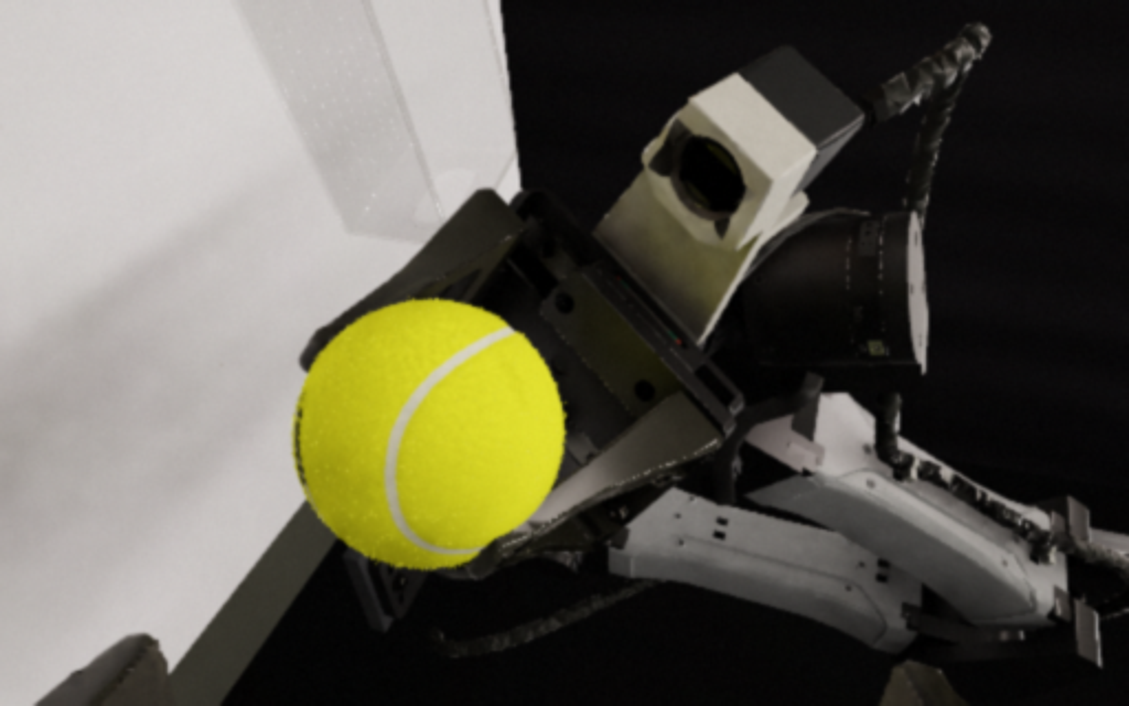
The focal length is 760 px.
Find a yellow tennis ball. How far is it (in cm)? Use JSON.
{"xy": [413, 442], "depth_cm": 15.7}
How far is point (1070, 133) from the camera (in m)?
1.33
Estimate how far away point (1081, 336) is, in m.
1.49
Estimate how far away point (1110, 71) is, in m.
1.27
